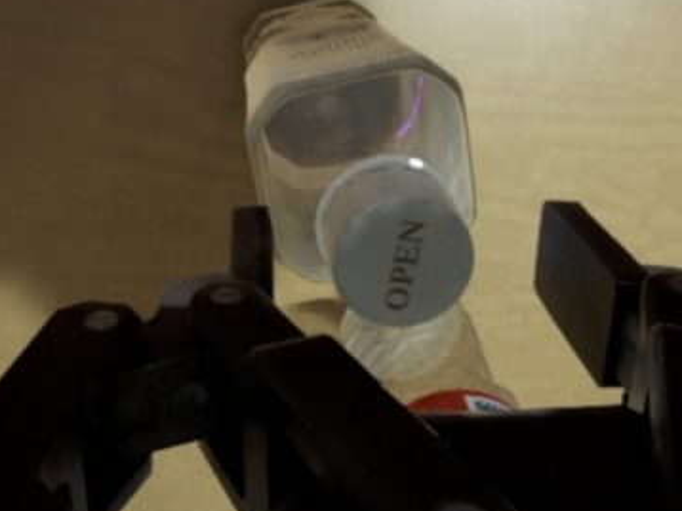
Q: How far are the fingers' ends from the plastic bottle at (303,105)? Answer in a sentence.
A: It's 4.7 centimetres.
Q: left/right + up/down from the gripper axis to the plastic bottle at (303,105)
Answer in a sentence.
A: Shift 1.9 centimetres to the left and 2.0 centimetres up.
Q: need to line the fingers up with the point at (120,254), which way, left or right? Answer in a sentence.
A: The answer is left.
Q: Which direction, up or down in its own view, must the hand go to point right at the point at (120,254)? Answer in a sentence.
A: Nudge it down.
